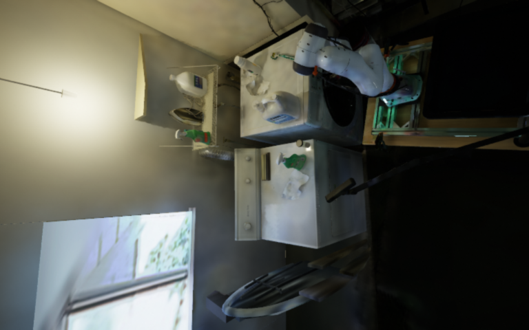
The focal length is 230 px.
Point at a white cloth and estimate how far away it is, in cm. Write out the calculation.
Location: (290, 192)
Edge pixels: (288, 199), (301, 172)
Span in pixels = √((301 - 288)² + (199 - 172)²) = 30 px
Real span ≈ 22.5 cm
Distance = focal length × real span / span in pixels = 230 × 22.5 / 30 = 172.5 cm
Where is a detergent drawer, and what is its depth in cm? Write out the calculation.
Location: (315, 118)
Edge pixels: (313, 92), (313, 127)
Span in pixels = 127 - 92 = 35 px
Real span ≈ 23.6 cm
Distance = focal length × real span / span in pixels = 230 × 23.6 / 35 = 155.1 cm
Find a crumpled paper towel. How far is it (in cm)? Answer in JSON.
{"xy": [260, 89], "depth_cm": 187.9}
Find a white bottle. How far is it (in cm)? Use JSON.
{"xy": [250, 65], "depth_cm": 180.9}
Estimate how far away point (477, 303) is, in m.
1.670
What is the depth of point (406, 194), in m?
2.018
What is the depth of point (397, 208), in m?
2.059
